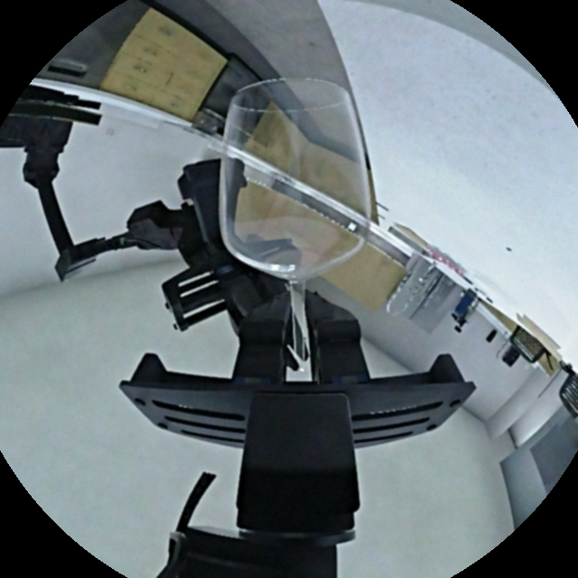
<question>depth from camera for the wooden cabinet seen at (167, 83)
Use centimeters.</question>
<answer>About 104.0 centimeters.</answer>
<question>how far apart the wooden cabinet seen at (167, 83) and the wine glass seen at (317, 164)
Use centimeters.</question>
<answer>About 200.7 centimeters.</answer>
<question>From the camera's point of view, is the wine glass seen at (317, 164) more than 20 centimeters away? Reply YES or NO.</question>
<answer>NO.</answer>
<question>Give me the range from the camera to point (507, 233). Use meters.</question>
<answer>About 0.197 meters.</answer>
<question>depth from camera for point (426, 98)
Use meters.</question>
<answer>About 0.102 meters.</answer>
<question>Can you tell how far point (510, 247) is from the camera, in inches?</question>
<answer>About 8.6 inches.</answer>
